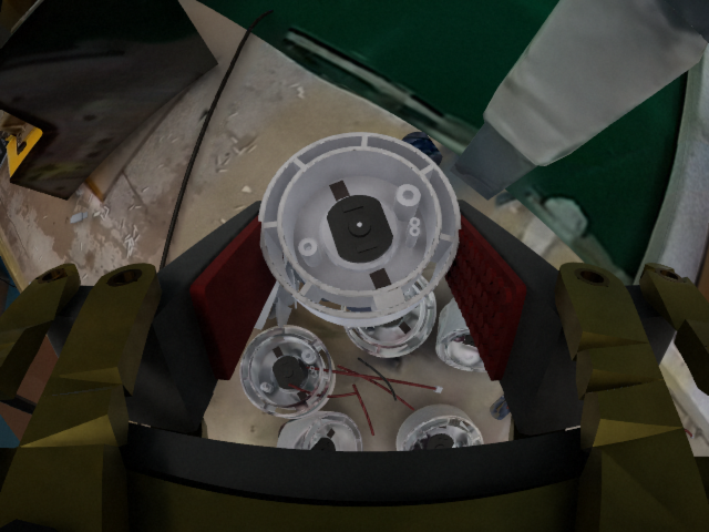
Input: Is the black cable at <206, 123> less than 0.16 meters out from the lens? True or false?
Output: false
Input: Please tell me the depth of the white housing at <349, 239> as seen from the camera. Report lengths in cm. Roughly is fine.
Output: ~9 centimeters
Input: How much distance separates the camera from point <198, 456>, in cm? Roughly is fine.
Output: ~2 centimeters
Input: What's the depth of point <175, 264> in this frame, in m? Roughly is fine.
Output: ~0.06 meters
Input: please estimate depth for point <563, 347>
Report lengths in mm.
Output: ~41 millimeters
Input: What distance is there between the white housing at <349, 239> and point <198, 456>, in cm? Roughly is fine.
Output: ~7 centimeters
